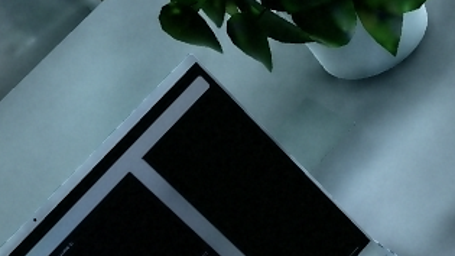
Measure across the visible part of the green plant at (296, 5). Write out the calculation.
True span ≈ 23.0 cm
Edges: (164, 5), (424, 5)
Apparent span = 424 - 164 = 260 px
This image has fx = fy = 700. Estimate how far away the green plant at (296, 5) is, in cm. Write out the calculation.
Depth = focal length × true span / apparent span = 700 × 23.0 / 260 = 61.9 cm
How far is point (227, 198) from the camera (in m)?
0.570
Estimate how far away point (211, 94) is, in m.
0.558
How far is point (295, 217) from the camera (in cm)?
58.8
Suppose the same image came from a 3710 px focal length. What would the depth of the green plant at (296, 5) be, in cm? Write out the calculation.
Depth = focal length × true span / apparent span = 3710 × 23.0 / 260 = 328.2 cm
